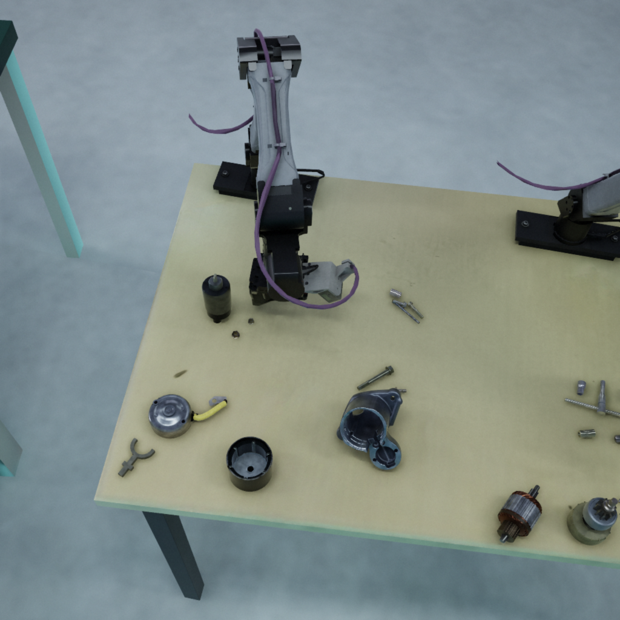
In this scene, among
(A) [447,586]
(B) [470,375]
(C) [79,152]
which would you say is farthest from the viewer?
(C) [79,152]

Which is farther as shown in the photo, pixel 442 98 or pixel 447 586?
pixel 442 98

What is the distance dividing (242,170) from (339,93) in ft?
4.936

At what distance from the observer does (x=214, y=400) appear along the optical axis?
3.904 ft

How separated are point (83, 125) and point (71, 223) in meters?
0.633

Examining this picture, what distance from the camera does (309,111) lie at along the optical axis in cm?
276.0

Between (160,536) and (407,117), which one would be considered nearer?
(160,536)

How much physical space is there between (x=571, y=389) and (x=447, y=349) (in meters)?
0.225

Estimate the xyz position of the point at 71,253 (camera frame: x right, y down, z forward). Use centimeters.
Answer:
(-78.0, -18.3, 229.2)

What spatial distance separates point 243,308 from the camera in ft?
4.261

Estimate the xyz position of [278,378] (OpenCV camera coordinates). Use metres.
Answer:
(-0.055, 0.118, 1.218)

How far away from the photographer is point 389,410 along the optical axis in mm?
1109

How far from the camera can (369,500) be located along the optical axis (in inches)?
43.33

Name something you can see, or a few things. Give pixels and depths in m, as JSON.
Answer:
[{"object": "silver end cap", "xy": [169, 424], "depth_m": 1.133}, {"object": "pinion drive", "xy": [594, 522], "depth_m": 1.026}, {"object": "grey drive housing", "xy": [360, 427], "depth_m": 1.145}, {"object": "black cup", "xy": [250, 460], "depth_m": 1.124}]

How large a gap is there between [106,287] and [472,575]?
54.27 inches

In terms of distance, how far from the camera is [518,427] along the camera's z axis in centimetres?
118.0

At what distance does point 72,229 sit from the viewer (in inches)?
87.58

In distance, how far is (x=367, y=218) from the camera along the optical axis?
1436 mm
